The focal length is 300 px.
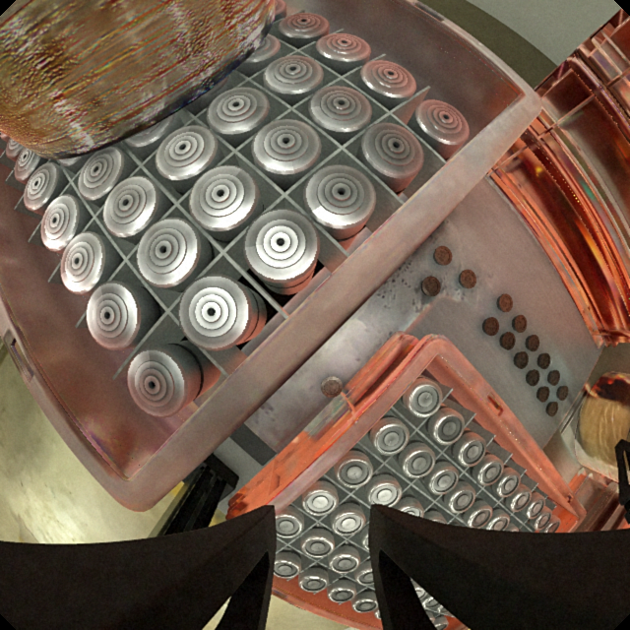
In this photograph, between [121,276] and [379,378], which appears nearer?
[121,276]

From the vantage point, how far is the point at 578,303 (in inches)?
13.53

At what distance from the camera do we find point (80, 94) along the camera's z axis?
8.0 centimetres

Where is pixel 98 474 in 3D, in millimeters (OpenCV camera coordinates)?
(-90, 67, 90)

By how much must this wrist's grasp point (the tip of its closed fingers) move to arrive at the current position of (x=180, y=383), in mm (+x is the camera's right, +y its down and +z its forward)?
(-67, -26, 62)

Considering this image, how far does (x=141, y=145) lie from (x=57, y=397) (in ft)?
0.464

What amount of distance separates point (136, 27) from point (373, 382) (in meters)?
0.323

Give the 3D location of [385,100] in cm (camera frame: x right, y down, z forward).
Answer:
(4.3, -13.1, 14.7)

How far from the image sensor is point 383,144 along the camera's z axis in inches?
5.39

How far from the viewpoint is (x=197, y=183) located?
135mm

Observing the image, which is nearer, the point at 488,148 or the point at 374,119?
the point at 488,148

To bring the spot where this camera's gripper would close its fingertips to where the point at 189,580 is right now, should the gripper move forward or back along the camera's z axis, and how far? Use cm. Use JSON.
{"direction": "back", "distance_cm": 4.9}

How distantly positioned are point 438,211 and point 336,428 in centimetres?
23.4

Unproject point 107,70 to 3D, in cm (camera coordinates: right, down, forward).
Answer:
(-9.1, -10.8, 7.7)

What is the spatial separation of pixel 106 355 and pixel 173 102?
0.491 feet

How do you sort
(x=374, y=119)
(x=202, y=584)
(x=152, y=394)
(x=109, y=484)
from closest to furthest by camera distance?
(x=202, y=584), (x=109, y=484), (x=152, y=394), (x=374, y=119)

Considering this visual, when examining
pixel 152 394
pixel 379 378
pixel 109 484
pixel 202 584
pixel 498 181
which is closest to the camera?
pixel 202 584

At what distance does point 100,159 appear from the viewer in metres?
0.129

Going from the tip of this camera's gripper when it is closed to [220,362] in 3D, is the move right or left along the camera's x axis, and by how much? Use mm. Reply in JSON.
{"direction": "left", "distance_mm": 50}

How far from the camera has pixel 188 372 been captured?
5.41 inches

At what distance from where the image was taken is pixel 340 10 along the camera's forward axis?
0.133 meters

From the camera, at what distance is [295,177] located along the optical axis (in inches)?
5.65

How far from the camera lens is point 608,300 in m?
0.284

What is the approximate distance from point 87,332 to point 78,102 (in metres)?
0.128

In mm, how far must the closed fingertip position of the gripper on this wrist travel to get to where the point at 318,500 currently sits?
190

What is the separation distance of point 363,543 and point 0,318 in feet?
1.082

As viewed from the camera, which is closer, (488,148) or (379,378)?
(488,148)
